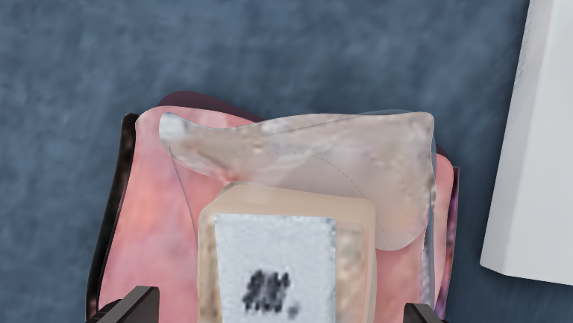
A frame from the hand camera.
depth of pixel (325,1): 0.219 meters
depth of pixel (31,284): 0.228 meters
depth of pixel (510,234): 0.197 meters
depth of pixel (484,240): 0.217 meters
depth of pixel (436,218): 0.196 meters
